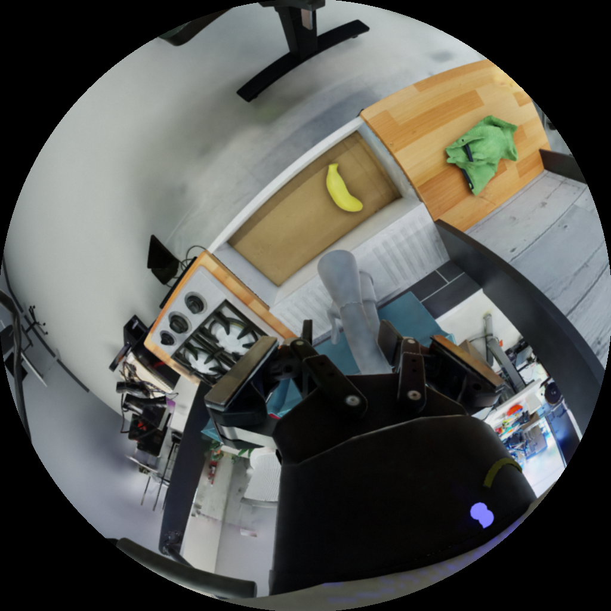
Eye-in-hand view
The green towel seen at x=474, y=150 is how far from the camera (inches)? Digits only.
7.0
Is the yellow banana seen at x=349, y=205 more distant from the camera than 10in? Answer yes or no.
Yes
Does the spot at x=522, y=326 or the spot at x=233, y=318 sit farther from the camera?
spot at x=233, y=318
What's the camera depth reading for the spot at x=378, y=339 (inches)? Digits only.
6.6
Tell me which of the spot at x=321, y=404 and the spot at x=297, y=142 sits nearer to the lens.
spot at x=321, y=404
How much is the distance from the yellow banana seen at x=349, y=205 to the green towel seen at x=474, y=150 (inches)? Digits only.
9.4
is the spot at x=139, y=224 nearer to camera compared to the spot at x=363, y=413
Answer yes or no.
No
